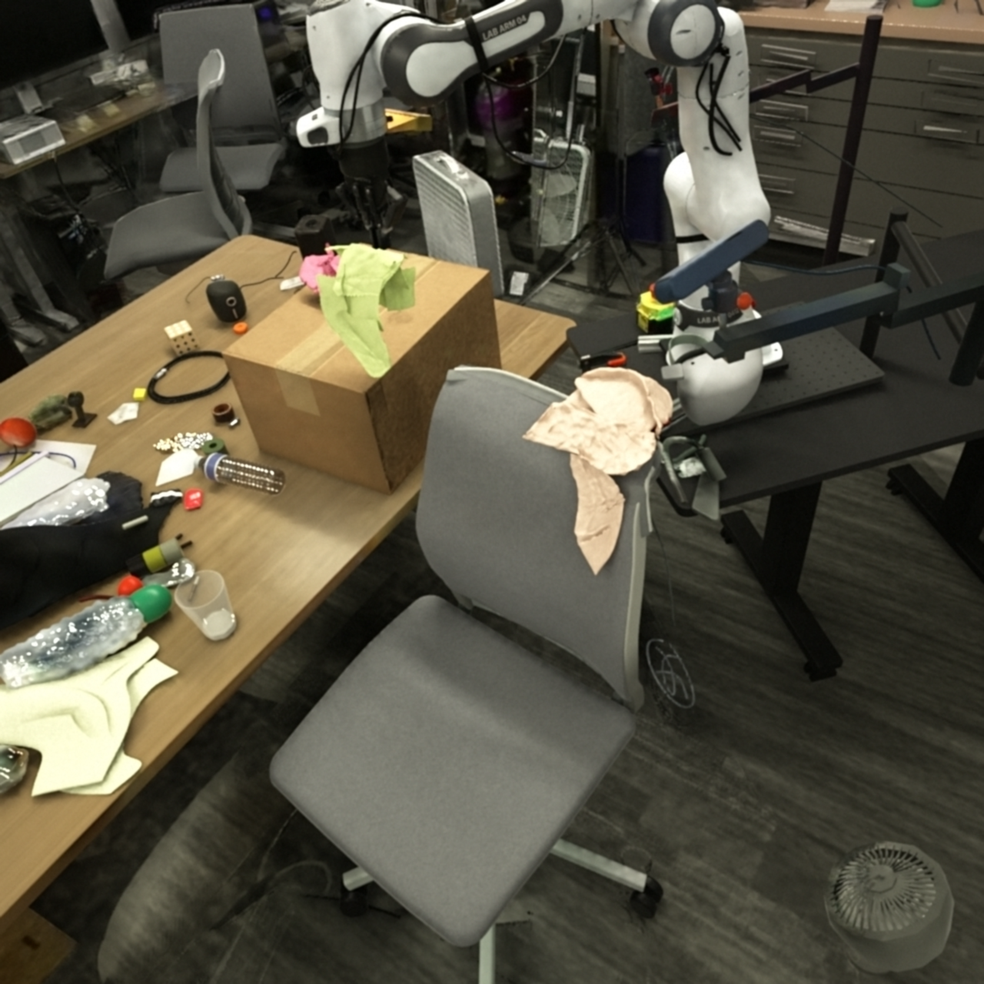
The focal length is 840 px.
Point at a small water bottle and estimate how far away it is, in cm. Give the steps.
Location: (226, 472)
Endpoints: (199, 462), (285, 484)
Size in pixels = √((285 − 199)² + (484 − 462)²) = 89 px
Physical size ≈ 19.5 cm
Distance = focal length × physical size ÷ size in pixels = 840 × 19.5 ÷ 89 = 184.0 cm
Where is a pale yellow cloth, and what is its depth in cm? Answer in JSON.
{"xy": [87, 700], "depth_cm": 135.5}
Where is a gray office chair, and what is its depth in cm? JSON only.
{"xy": [432, 759], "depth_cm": 145.1}
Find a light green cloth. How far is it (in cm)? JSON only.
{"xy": [352, 297], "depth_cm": 139.2}
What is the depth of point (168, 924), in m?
1.846
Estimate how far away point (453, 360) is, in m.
1.753
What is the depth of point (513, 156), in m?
1.282
